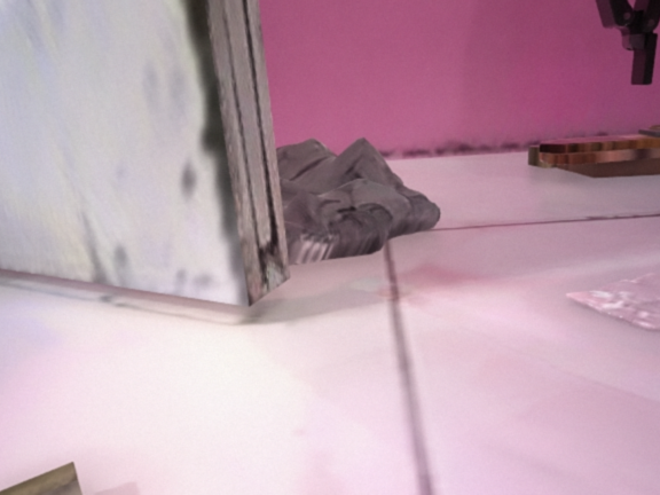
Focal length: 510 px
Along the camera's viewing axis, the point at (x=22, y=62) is 22.5cm out.
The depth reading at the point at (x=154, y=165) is 20.8cm.
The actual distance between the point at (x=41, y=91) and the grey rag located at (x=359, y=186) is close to 16.6cm.
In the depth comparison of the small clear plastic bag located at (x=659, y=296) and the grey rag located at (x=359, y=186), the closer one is the small clear plastic bag.
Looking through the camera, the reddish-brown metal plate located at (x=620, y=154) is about 40.1cm away.
